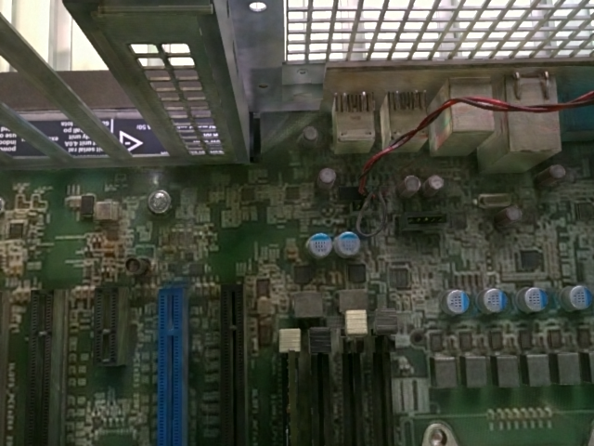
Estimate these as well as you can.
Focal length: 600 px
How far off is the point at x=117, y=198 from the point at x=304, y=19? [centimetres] 9.6 centimetres
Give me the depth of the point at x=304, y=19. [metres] 0.154 metres
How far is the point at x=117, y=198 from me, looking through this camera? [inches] 8.2 inches
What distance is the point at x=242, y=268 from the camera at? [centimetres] 20.6 centimetres
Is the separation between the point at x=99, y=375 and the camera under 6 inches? No
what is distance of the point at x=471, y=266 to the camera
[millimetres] 208 millimetres
